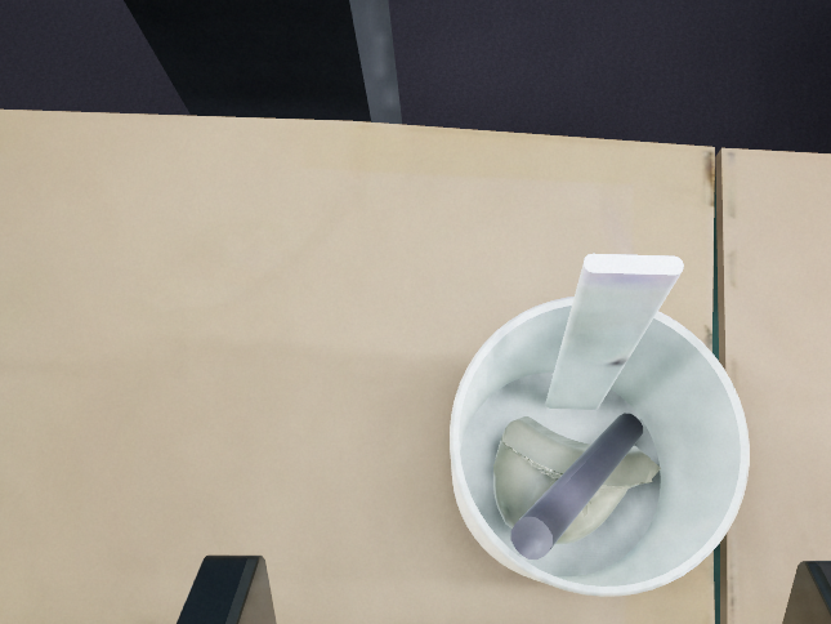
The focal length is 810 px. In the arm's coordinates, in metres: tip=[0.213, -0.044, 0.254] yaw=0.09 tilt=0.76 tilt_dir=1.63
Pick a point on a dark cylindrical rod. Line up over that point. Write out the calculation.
Dark cylindrical rod: pixel (570, 486)
Spot straight below the gripper: (477, 567)
Offset right in the image ≈ 0.024 m
Offset up in the image ≈ 0.023 m
Image right, in the arm's axes = (cos(yaw), sin(yaw)) = (cos(0.09), sin(0.09)) = (0.996, 0.090)
Image up, in the arm's axes = (-sin(yaw), cos(yaw)) = (-0.090, 0.996)
Move = offset right · image right + offset up · image up = 0.024 · (0.996, 0.090) + 0.023 · (-0.090, 0.996) = (0.022, 0.025) m
Target = tip + move = (0.213, -0.044) + (0.022, 0.025) = (0.235, -0.019) m
Distance to move = √(0.022² + 0.025²) = 0.033 m
Lined up already (within 0.02 m)? 0.033 ≥ 0.02, so no
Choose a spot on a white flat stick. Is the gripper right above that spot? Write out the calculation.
White flat stick: pixel (602, 347)
Spot straight below the gripper: (477, 567)
Offset right in the image ≈ 0.030 m
Offset up in the image ≈ 0.059 m
Image right, in the arm's axes = (cos(yaw), sin(yaw)) = (cos(0.09), sin(0.09)) = (0.996, 0.090)
Image up, in the arm's axes = (-sin(yaw), cos(yaw)) = (-0.090, 0.996)
Move = offset right · image right + offset up · image up = 0.030 · (0.996, 0.090) + 0.059 · (-0.090, 0.996) = (0.025, 0.061) m
Target = tip + move = (0.213, -0.044) + (0.025, 0.061) = (0.238, 0.017) m
Distance to move = √(0.025² + 0.061²) = 0.066 m
Lined up (within 0.02 m)? 0.066 ≥ 0.02, so no
